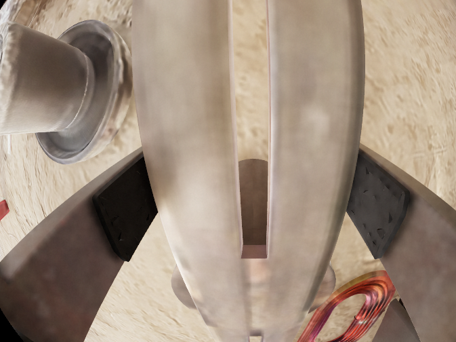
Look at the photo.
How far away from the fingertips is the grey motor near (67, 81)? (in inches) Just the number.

9

